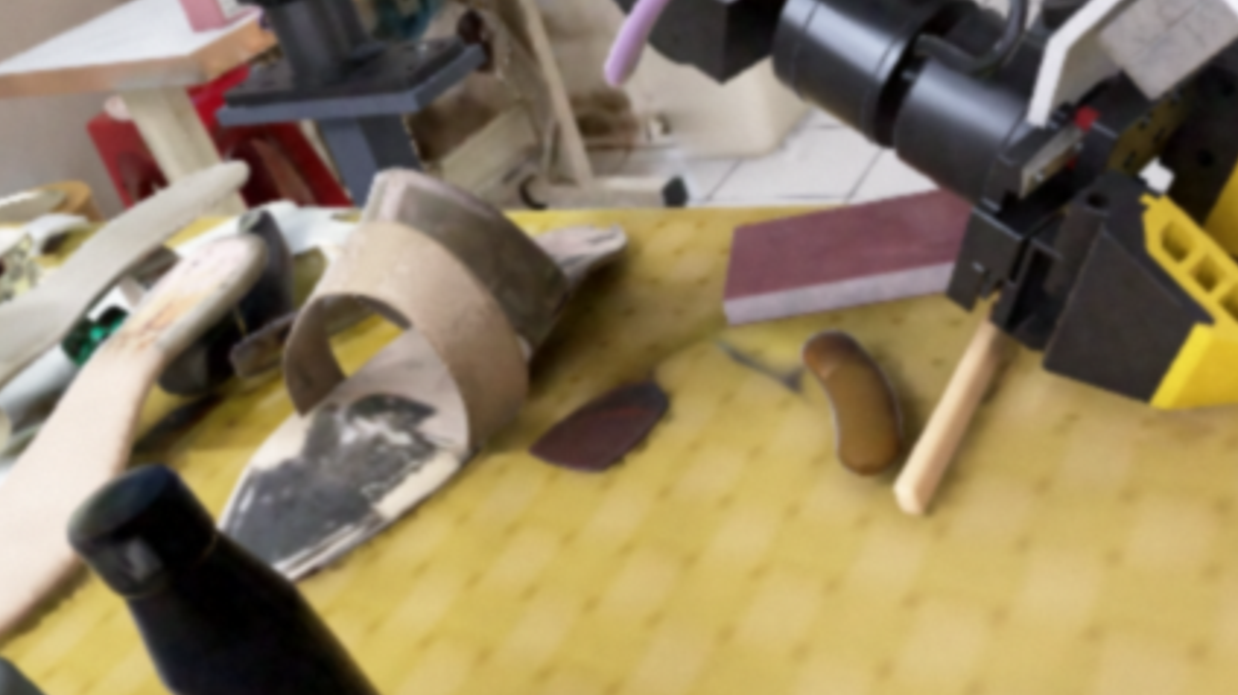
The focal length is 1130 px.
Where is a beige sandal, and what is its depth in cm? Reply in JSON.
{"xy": [343, 483], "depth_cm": 40.7}
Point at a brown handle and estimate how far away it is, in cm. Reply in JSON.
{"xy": [865, 430], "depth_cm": 33.6}
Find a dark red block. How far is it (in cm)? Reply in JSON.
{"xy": [827, 270], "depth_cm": 41.7}
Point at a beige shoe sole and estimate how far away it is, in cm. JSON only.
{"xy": [4, 264], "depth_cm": 61.2}
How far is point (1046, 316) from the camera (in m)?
0.353
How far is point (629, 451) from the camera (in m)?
0.381
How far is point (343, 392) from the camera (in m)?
0.446
